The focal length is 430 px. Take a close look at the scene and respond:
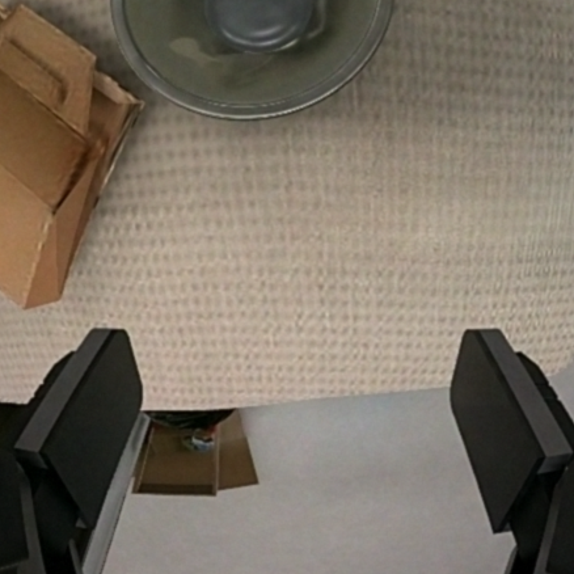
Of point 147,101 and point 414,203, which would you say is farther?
point 414,203

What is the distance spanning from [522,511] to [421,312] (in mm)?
251

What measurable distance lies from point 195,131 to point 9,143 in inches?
4.38

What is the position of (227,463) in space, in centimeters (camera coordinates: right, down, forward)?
(-21.6, 62.3, 143.9)

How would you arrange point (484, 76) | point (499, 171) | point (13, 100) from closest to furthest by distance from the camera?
point (13, 100)
point (484, 76)
point (499, 171)

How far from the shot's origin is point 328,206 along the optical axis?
0.877 ft

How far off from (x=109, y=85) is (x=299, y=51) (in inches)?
4.28

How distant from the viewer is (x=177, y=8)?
20.5 centimetres

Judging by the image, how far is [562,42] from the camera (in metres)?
0.21

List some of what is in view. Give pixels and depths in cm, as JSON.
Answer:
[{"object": "brown cardboard box", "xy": [20, 174], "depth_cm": 19.7}]

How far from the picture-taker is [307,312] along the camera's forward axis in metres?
0.30

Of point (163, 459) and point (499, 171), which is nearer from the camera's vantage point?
point (499, 171)

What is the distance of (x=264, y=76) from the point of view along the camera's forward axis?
0.22m

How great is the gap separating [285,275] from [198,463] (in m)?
1.36

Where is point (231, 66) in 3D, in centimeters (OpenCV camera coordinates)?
(-3.3, -12.5, 22.3)

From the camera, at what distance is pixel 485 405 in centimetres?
7.2

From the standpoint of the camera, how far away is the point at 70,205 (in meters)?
0.22

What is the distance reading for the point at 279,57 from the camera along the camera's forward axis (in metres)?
0.22
